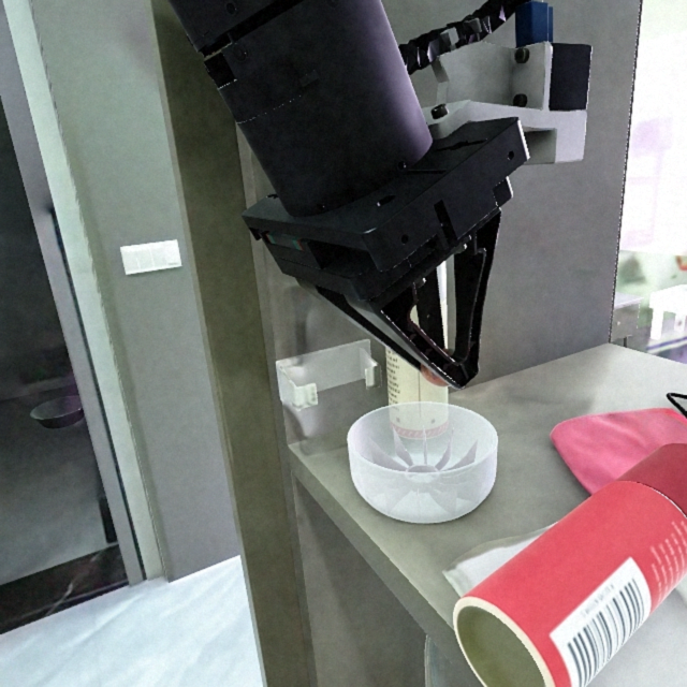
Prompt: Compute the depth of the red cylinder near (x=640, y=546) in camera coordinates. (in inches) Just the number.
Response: 6.2

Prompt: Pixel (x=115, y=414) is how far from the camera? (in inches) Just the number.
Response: 70.0

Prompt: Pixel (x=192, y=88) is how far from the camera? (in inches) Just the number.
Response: 9.8

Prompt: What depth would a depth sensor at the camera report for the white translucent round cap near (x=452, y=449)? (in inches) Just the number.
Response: 10.8

